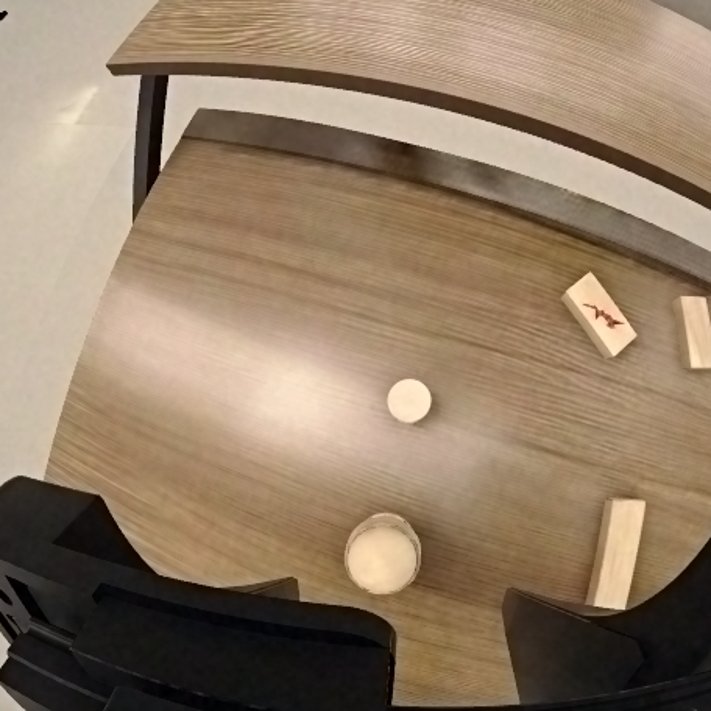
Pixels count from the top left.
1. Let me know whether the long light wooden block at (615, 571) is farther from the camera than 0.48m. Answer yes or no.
No
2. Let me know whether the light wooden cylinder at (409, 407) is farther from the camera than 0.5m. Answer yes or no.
No
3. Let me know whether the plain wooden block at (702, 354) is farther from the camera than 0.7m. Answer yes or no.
No
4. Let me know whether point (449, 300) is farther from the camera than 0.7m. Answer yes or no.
No
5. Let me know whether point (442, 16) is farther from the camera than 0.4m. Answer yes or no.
No
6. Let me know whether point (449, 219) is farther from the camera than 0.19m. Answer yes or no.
Yes
